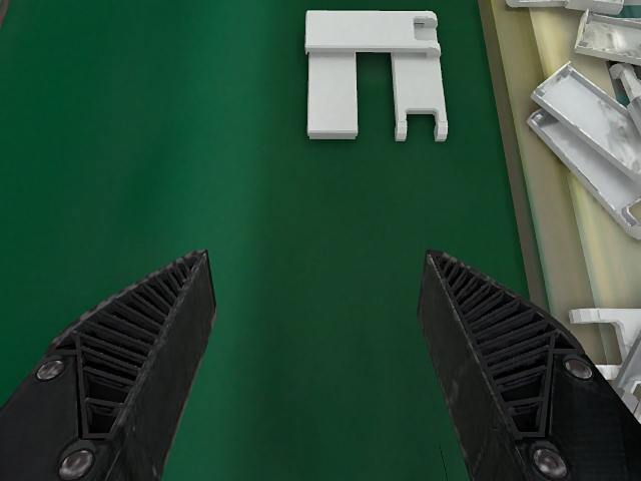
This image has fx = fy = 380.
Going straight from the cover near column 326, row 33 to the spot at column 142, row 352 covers 285 mm.
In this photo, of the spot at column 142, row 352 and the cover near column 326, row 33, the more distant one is the cover near column 326, row 33.
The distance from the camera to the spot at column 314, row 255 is 259 mm.
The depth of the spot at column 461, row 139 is 288 mm.
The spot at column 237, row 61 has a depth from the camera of 314 mm.
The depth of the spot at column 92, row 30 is 325 mm.
